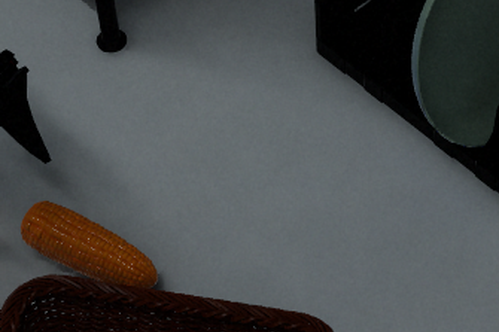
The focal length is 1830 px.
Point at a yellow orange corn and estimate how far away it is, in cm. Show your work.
Location: (100, 252)
Endpoints: (24, 215), (156, 282)
Size in pixels = √((156 − 24)² + (282 − 215)²) = 148 px
Actual size ≈ 13.4 cm
Distance = focal length × actual size ÷ size in pixels = 1830 × 13.4 ÷ 148 = 165.7 cm
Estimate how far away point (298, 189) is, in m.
1.691
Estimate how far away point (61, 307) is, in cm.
160.9
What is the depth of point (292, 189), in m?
1.691
